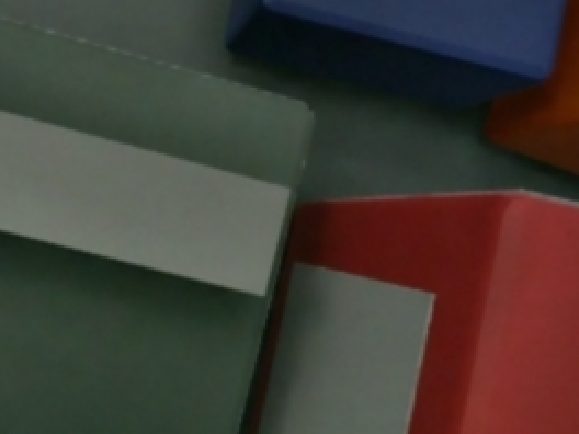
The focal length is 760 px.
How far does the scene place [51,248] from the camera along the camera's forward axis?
0.09 metres

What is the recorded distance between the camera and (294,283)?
0.11m

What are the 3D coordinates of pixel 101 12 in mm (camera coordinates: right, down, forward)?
(-30, -33, 116)

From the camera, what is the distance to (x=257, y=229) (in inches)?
3.21

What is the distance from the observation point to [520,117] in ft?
0.40

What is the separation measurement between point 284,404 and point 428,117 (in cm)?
5.5

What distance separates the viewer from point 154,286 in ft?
0.29

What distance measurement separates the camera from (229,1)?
0.12 m

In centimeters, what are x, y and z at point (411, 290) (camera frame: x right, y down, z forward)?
(1.1, 0.7, 7.6)

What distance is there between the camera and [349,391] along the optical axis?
0.278 ft

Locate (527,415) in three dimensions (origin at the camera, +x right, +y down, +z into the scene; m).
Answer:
(0.019, 0.016, 0.065)

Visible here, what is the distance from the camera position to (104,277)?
0.285 feet

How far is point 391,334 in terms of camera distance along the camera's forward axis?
0.08m
